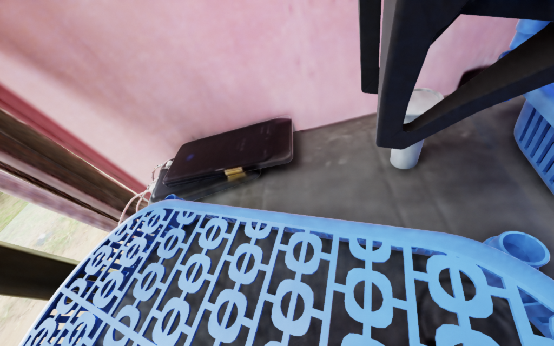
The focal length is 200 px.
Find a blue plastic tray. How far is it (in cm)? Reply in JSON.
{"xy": [520, 283], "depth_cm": 7.3}
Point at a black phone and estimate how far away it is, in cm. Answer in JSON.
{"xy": [217, 159], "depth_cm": 24.5}
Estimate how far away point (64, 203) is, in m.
0.266
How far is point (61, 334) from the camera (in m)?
0.125
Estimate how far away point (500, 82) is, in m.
0.063
